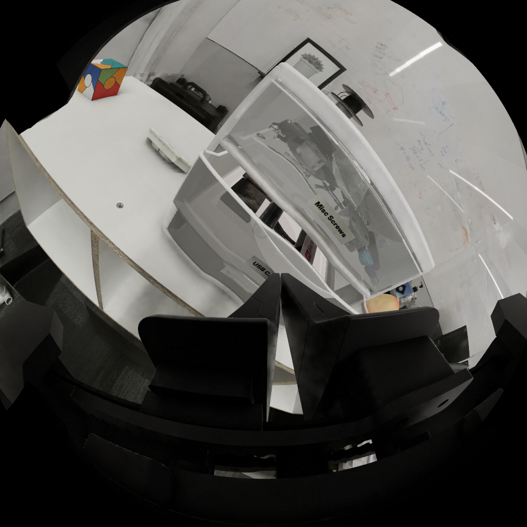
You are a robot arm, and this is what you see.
Query: Left or right: which way must the jaws travel to line up with the puzzle cube at x=113, y=89?
Result: left
Query: Quick one: lateral offset from the jaws to the spot at x=137, y=241? I need it in centimetres. Round it. Spell it out.
Result: twelve centimetres to the left
Query: What do the fingertips have to move, sideways, up/down and forward/back, to reach the spot at x=168, y=139? I need it in centimetres. Round it. Spell it out.
Result: fifteen centimetres to the left, twelve centimetres up, twenty centimetres forward
